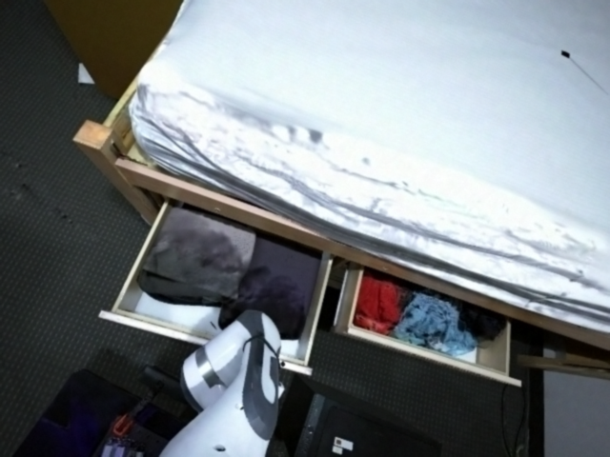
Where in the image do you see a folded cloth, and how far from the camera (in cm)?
(215, 271), 95.1 cm

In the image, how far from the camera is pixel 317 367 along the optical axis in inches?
61.18

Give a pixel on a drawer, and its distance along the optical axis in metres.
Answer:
(496,363), 1.059 metres

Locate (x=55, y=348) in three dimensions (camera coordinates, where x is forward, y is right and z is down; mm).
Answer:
(1364, -1156, 559)

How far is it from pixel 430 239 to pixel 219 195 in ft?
1.71

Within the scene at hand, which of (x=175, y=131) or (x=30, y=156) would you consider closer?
(x=175, y=131)

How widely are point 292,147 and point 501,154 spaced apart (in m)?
0.50

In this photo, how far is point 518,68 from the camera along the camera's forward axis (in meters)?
0.80

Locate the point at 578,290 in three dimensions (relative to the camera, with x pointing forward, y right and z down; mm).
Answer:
(671, 624, 143)

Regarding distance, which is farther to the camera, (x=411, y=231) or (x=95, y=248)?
(x=95, y=248)

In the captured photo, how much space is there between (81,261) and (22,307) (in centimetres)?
30.4

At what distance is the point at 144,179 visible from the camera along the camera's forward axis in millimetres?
765

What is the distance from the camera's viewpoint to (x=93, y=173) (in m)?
1.64

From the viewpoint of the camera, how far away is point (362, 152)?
1.963 ft

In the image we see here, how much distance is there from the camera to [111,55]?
137.8cm

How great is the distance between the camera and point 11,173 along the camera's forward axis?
155.8 cm

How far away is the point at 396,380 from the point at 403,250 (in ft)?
3.99

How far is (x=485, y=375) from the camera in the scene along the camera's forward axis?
3.121 feet

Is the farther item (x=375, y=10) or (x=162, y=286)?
(x=162, y=286)
